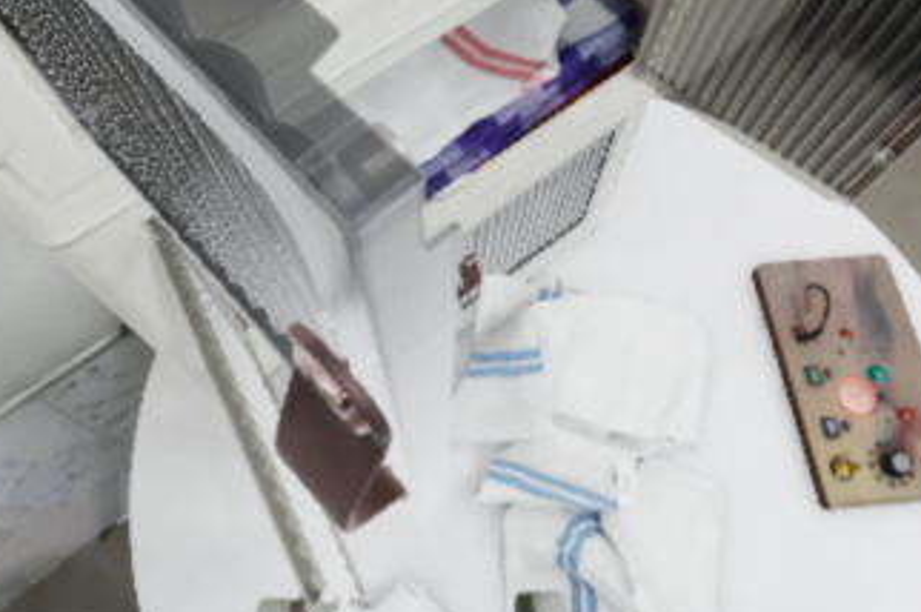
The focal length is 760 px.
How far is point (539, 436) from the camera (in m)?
0.746
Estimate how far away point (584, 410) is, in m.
0.780
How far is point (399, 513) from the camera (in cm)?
77.1
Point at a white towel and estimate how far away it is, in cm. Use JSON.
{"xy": [630, 593], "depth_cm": 63.6}
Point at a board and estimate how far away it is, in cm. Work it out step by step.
Pixel: (873, 378)
Edges: (826, 257), (900, 505)
Size in the image = √((900 − 826)² + (505 − 257)²) = 259 px
Physical size ≈ 26.4 cm
Distance = focal length × physical size ÷ size in the image = 760 × 26.4 ÷ 259 = 77.5 cm
